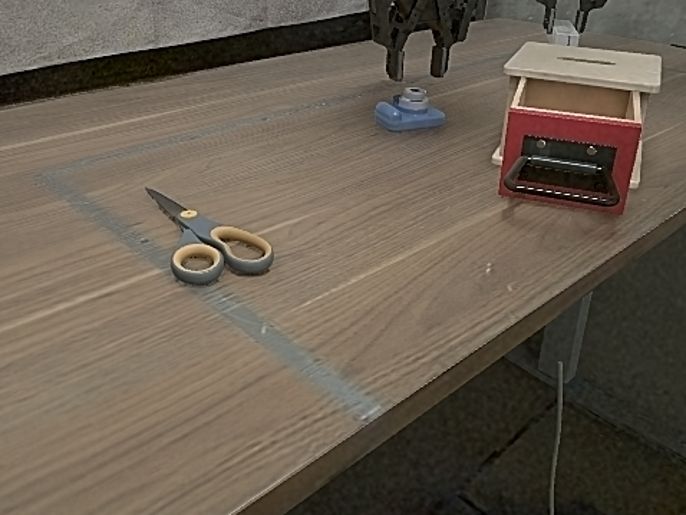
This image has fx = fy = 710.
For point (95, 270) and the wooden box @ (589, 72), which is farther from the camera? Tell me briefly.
Looks like the wooden box @ (589, 72).
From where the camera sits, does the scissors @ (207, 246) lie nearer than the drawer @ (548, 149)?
yep
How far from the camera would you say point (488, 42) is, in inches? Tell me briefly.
About 54.9 in.
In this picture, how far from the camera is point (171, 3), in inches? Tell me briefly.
38.2 in or so.
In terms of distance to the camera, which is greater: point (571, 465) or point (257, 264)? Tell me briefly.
point (571, 465)
